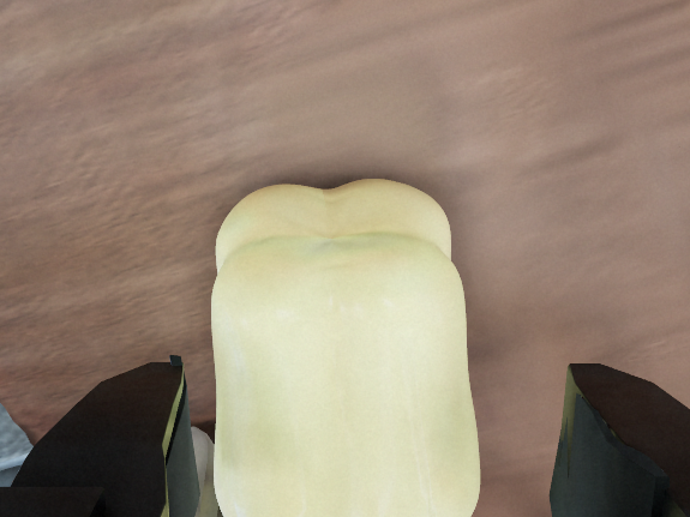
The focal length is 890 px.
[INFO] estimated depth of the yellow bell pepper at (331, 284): 12 cm
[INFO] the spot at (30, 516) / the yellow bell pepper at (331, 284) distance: 5 cm
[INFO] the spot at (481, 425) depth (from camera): 19 cm
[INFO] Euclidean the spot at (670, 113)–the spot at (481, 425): 8 cm
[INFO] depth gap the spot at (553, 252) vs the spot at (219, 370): 3 cm
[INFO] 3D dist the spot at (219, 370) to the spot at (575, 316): 7 cm
